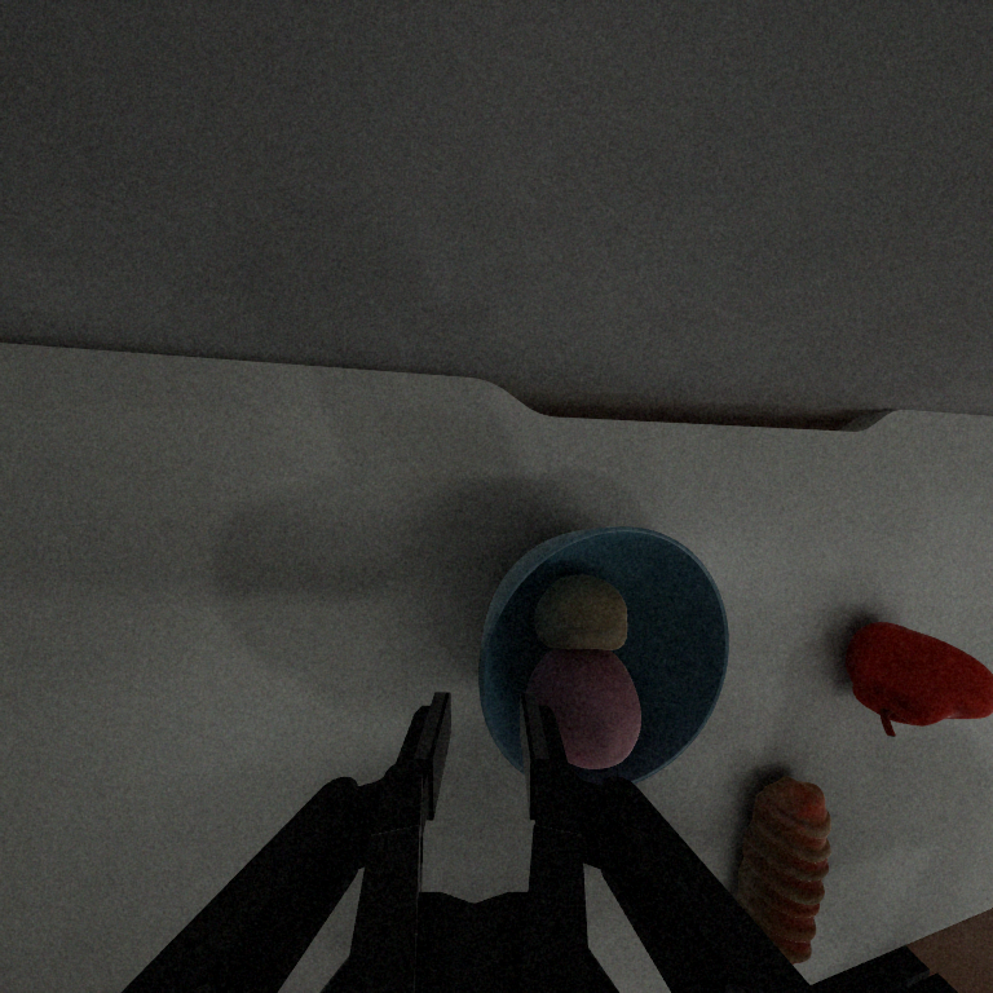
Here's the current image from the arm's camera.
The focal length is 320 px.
**In the wrist view, how should the gripper be shifted to sit in line with point (x=508, y=852)?
A: 1.5 cm to the right / 18.9 cm up
B: 1.5 cm to the right / 18.9 cm down**
B

**How far in the gripper's pointing direction does the red round fruit seen at (x=897, y=666) lie beyond the fingertips?
A: 13.3 cm
B: 23.8 cm
C: 42.6 cm**
A

**Is it point (x=164, y=887) or point (x=841, y=508) that's closer to the gripper fingers?
A: point (x=164, y=887)
B: point (x=841, y=508)**
A

**With respect to the gripper, is the red round fruit seen at (x=897, y=666) located on the left or on the right?
A: left
B: right**
B

**How far must the end effector move forward until its tips are level with point (x=508, y=852)?
A: 15.8 cm
B: 10.3 cm**
B

